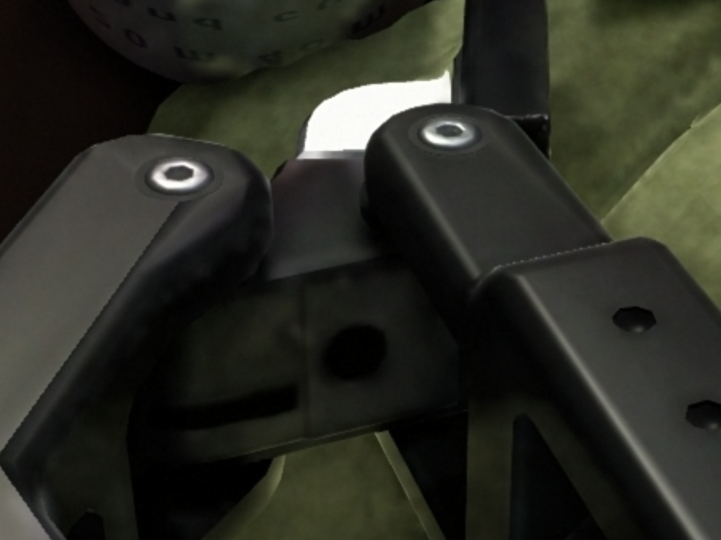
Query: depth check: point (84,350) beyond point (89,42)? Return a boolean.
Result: false
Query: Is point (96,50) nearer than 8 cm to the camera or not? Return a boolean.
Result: false
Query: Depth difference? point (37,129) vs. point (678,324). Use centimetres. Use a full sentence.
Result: Point (37,129) is farther from the camera than point (678,324) by 11.1 cm.
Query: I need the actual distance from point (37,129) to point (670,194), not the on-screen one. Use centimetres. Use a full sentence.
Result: The direct distance between point (37,129) and point (670,194) works out to 8.4 cm.
